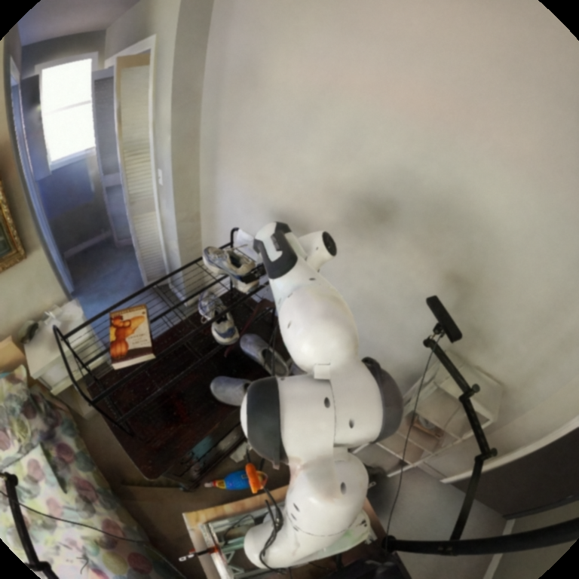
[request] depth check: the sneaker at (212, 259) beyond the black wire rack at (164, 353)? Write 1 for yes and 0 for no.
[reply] 1
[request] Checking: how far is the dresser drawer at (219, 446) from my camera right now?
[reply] About 43.3 in
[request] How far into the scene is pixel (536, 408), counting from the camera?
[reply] About 28.9 in
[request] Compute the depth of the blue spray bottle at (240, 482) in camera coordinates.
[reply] About 48.3 in
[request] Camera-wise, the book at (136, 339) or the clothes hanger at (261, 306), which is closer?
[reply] The book
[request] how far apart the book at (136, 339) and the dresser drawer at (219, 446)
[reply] About 30.0 in
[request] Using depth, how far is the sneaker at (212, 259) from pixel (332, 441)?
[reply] About 31.4 in
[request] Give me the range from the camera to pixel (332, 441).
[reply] About 10.6 in
